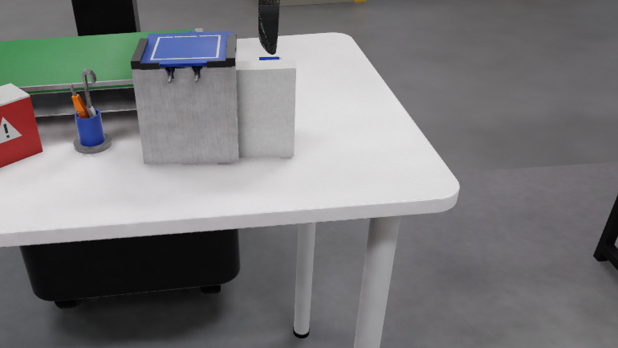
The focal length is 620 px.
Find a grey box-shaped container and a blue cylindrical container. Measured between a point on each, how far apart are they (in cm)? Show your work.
Grey box-shaped container: at (170, 114), depth ≈ 82.6 cm
Blue cylindrical container: at (92, 138), depth ≈ 90.3 cm
Gap across the image ≈ 12.0 cm
Depth gap = 90.3 - 82.6 = 7.7 cm
Straight-line distance = √(gap across the image² + depth gap²) = √(12.0² + 7.7²) = 14.3 cm
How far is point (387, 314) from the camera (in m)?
1.739
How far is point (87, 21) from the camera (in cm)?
156.5
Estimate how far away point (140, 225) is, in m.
0.764
